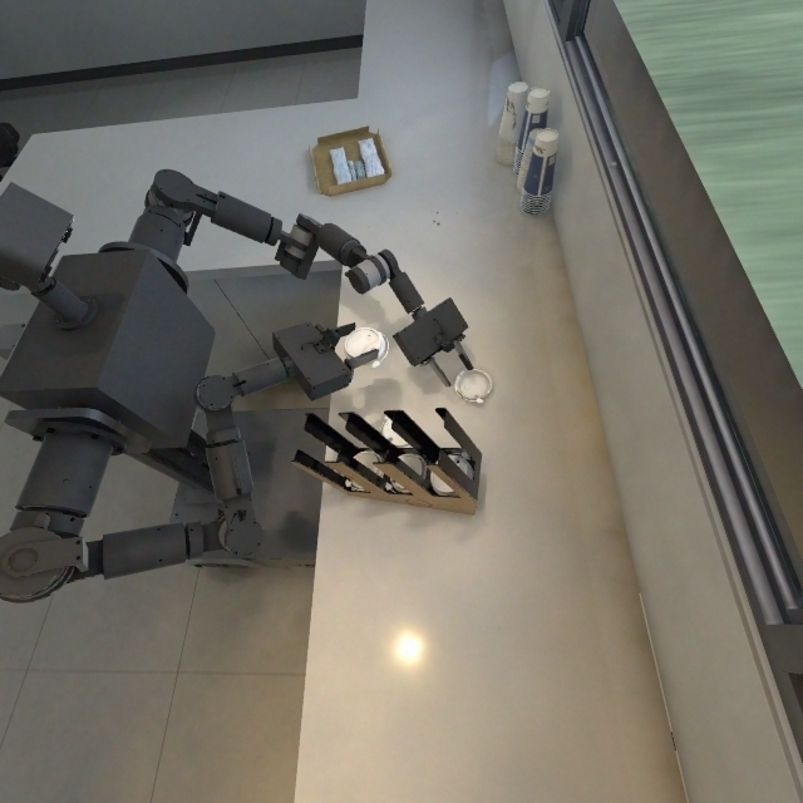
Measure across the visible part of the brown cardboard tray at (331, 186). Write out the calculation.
Real span ≈ 26.6 cm
Opposite edges: (313, 169), (384, 152)
Apparent span = √((384 − 313)² + (169 − 152)²) = 73 px
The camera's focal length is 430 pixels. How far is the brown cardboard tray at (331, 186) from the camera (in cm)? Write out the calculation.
Depth = focal length × real span / apparent span = 430 × 26.6 / 73 = 156.7 cm
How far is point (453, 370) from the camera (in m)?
1.105
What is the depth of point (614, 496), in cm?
92.0
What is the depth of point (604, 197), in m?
0.927
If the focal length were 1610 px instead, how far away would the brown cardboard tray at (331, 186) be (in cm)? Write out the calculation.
Depth = focal length × real span / apparent span = 1610 × 26.6 / 73 = 586.7 cm
